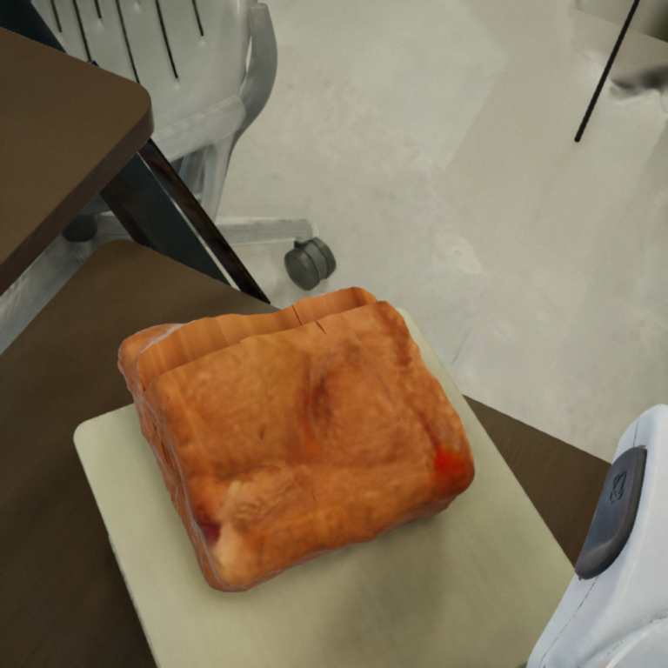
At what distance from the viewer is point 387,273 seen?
1.460 meters

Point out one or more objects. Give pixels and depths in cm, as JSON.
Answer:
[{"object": "orange-brown block", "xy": [291, 481], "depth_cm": 30.0}]

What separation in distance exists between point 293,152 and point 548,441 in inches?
45.93

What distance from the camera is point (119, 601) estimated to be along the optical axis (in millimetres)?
436

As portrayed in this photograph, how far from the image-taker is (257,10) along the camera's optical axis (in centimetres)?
86.9

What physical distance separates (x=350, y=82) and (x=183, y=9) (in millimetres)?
904

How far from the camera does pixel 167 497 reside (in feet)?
1.139

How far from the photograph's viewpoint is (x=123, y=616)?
1.417ft

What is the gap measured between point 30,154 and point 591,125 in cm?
143.4

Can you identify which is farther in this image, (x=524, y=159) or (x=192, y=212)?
(x=524, y=159)

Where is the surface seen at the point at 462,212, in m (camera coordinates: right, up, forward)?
(0.210, 0.199, 1.544)

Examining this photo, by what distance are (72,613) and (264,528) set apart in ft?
0.585

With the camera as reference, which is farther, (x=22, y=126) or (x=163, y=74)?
(x=163, y=74)

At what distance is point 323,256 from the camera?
1.388 m

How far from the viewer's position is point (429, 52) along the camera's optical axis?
1768 millimetres

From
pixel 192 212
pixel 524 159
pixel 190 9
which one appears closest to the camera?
pixel 192 212

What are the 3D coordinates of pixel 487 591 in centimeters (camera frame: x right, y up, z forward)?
(5.4, -9.2, 33.5)

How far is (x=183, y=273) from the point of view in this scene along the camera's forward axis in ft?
1.792
